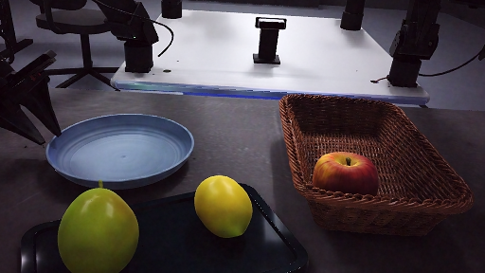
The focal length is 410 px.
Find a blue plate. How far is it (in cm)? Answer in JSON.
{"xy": [77, 158], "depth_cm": 57.1}
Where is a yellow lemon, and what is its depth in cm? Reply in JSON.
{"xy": [216, 195], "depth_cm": 42.1}
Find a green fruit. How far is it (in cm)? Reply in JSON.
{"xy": [101, 225], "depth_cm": 35.3}
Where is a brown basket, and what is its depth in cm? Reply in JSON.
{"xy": [371, 124], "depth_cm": 66.9}
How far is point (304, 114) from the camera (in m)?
0.670
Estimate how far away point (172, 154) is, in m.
0.597
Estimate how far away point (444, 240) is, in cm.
47.1
